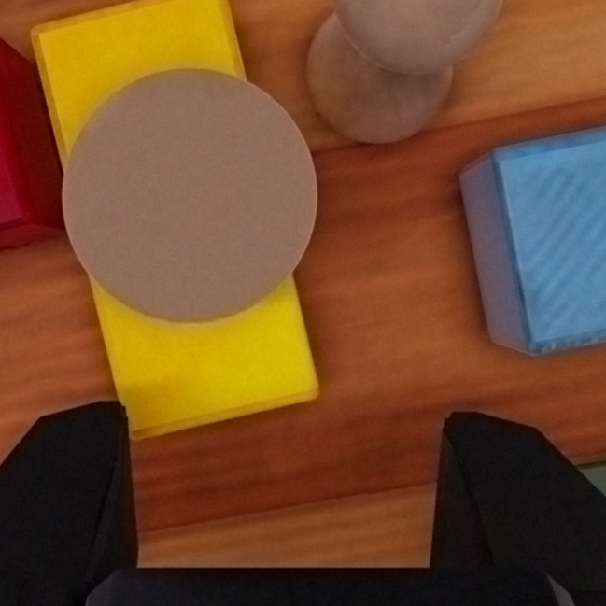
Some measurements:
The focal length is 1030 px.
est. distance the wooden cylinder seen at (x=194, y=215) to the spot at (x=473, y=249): 7.0 cm
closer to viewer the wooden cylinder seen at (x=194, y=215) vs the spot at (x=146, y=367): The wooden cylinder seen at (x=194, y=215)
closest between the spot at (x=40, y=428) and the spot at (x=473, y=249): The spot at (x=40, y=428)
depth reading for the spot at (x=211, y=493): 17.5 cm
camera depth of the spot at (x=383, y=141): 17.2 cm
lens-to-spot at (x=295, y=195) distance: 11.4 cm
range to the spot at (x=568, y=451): 17.6 cm
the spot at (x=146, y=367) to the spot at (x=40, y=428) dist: 2.8 cm
